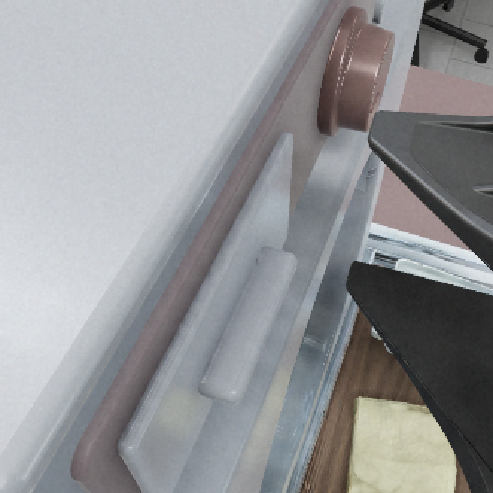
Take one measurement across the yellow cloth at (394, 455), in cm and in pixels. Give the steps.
Actual size ~ 10.1 cm
Endpoints: (350, 452), (455, 461)
Size in the image = sqrt((455 - 350)**2 + (461 - 452)**2) = 105 px
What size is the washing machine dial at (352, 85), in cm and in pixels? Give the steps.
Actual size ~ 3.8 cm
Endpoints: (342, 127), (368, 23)
Size in the image = sqrt((368 - 342)**2 + (127 - 23)**2) = 107 px
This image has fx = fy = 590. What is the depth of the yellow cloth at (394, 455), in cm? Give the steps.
Distance = focal length * actual size / size in the image = 590 * 10.1 / 105 = 56.8 cm
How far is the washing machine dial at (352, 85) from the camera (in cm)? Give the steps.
Distance = focal length * actual size / size in the image = 590 * 3.8 / 107 = 21.0 cm
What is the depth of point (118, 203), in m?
0.12
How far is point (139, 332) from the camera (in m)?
0.12
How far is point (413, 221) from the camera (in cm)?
92.8
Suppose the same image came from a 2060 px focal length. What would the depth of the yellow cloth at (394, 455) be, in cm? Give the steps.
Distance = focal length * actual size / size in the image = 2060 * 10.1 / 105 = 198.2 cm
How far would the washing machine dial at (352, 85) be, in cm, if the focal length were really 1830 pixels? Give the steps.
Distance = focal length * actual size / size in the image = 1830 * 3.8 / 107 = 65.0 cm
